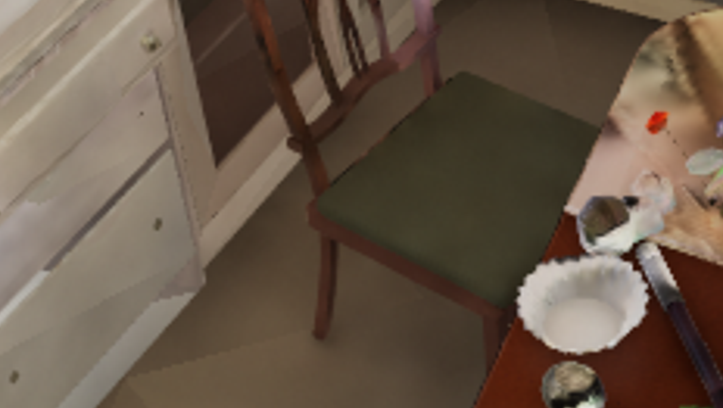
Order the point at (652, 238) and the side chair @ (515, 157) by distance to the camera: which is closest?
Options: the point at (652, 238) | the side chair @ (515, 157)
the point at (652, 238)
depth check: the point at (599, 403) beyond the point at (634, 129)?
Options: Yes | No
No
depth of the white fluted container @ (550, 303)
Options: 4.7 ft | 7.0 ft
7.0 ft
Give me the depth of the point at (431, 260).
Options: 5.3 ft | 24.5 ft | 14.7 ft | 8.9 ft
8.9 ft
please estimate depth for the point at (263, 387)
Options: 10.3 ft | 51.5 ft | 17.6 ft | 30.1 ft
10.3 ft
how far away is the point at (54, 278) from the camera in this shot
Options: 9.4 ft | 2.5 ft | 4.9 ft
9.4 ft
